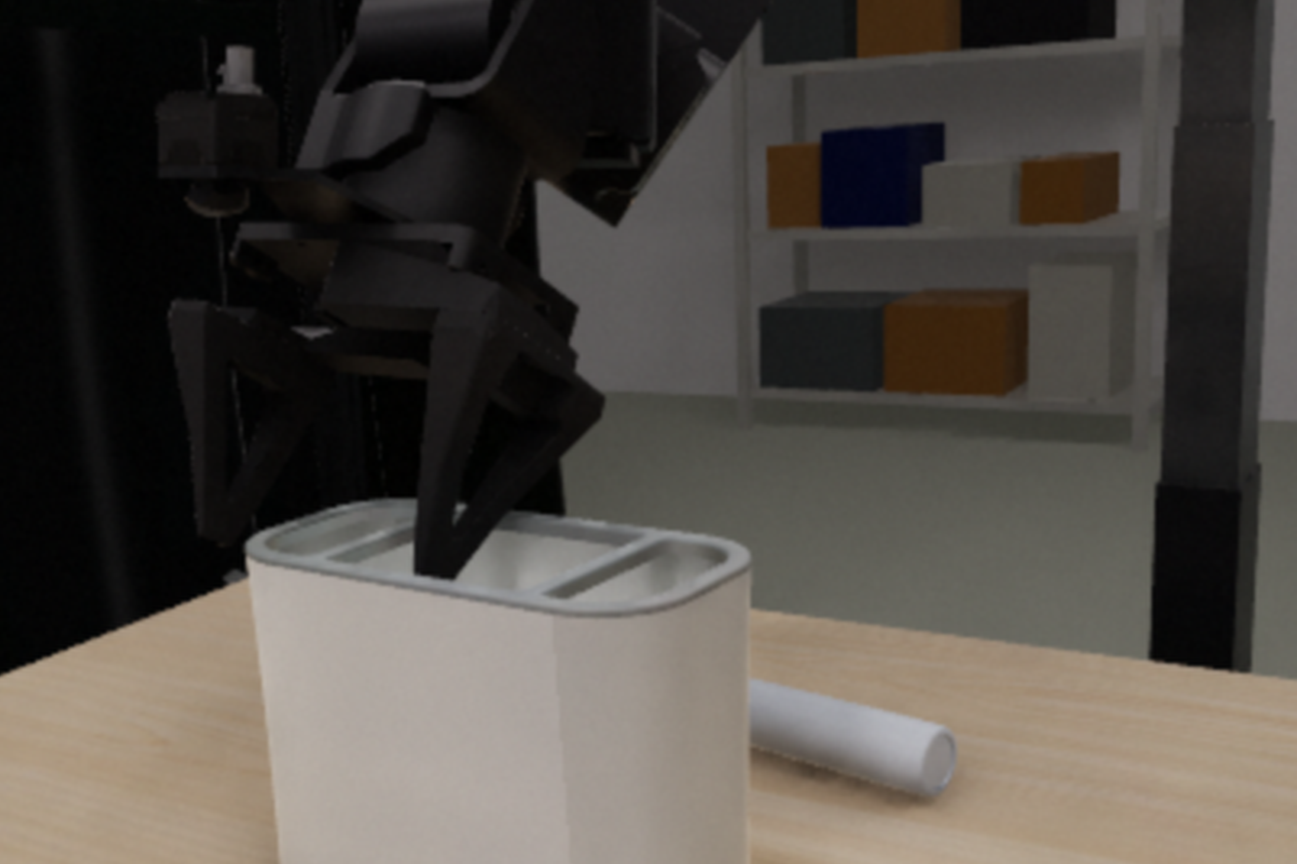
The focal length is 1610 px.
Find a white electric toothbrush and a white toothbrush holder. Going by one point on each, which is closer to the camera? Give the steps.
White electric toothbrush: pixel (826, 726), depth ≈ 56.5 cm
White toothbrush holder: pixel (554, 681), depth ≈ 41.5 cm
Comparison: 41.5 < 56.5
Closer to the camera: white toothbrush holder
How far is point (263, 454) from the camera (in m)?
0.554
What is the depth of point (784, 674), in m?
0.674
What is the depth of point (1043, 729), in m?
0.601
